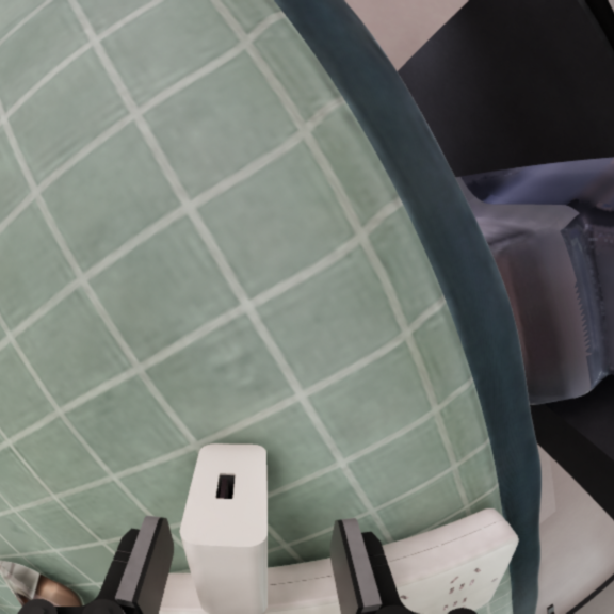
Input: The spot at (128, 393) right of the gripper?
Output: Nope.
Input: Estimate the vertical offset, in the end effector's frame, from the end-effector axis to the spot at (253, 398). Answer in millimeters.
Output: 40 up
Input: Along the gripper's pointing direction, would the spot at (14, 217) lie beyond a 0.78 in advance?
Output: Yep.
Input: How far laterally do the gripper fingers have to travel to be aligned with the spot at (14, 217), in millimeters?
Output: 92 to the left
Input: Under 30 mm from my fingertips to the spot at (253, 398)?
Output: Nope.
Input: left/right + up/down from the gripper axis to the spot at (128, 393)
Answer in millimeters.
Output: 48 to the left, then 40 up
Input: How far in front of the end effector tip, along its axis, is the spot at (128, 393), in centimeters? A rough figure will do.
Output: 3
